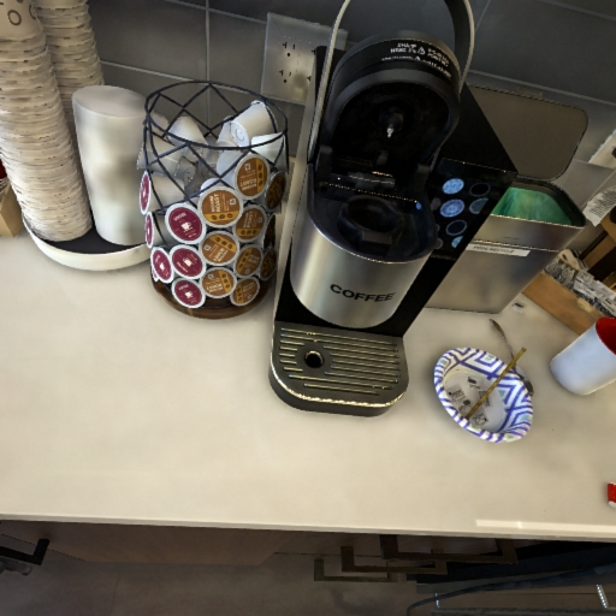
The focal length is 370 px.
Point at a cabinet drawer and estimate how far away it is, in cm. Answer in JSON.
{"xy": [351, 546], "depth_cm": 72.6}
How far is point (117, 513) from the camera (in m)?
0.406
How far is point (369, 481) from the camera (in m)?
0.478
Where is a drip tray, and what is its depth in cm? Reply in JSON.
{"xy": [349, 380], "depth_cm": 51.4}
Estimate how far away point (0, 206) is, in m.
0.566
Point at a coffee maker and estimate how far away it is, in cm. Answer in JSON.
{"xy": [400, 143], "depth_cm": 34.9}
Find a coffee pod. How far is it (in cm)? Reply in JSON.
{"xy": [218, 206], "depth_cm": 42.2}
